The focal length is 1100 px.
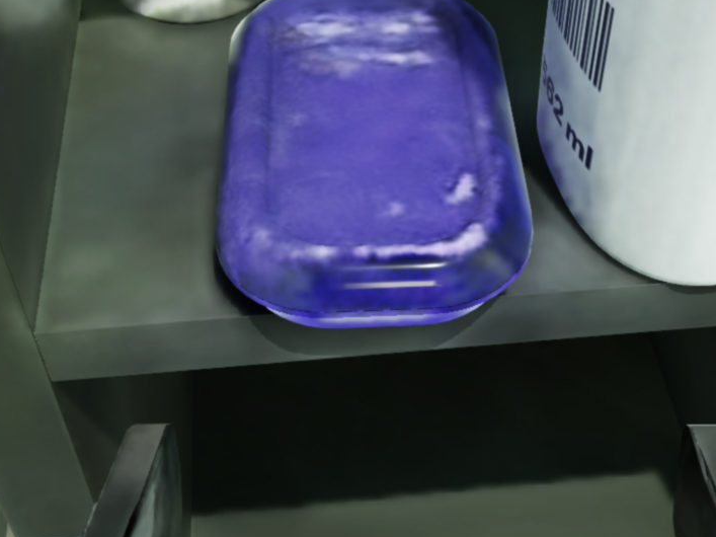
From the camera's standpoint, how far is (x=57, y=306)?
24.2 cm

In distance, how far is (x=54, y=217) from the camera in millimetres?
261

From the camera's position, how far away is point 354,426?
0.522 meters

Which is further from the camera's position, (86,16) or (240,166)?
(86,16)

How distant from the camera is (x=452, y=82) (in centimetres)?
26.2

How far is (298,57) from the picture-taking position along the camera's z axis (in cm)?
26.9

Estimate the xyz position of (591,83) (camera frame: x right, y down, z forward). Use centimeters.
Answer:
(4.9, -3.8, 22.6)

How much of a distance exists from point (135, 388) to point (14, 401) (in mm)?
114

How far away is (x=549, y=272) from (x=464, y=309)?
0.026m

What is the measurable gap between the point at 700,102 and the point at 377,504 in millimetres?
325

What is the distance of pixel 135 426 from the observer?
177 mm

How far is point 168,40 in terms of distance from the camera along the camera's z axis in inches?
12.13

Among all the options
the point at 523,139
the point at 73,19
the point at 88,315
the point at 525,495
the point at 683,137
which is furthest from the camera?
the point at 525,495

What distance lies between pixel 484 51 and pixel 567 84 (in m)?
0.035

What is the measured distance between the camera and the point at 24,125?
0.244m

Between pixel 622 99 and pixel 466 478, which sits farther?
pixel 466 478

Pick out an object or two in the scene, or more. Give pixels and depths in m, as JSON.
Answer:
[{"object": "purple rounded block", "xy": [317, 222], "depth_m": 0.230}]

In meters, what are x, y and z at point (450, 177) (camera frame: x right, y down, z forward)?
(0.020, -0.020, 0.239)
